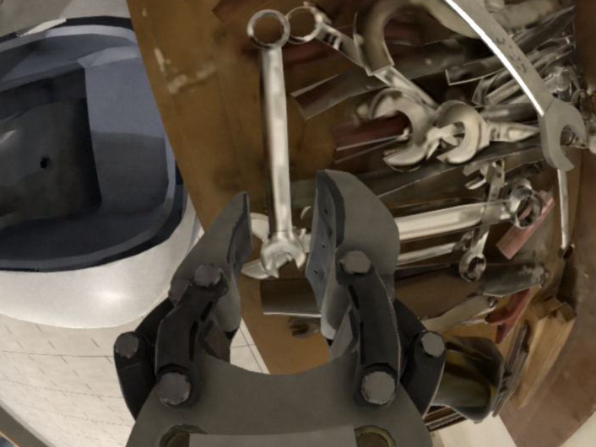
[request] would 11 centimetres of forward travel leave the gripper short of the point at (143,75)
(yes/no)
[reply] yes
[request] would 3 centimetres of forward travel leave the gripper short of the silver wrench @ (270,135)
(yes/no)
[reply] yes
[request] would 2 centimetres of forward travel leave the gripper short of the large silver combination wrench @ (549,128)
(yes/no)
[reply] yes
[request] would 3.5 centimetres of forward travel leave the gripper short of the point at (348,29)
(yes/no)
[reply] yes
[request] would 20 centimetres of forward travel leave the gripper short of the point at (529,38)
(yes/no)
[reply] no
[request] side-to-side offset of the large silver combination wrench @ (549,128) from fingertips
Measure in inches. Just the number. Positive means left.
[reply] -7.1
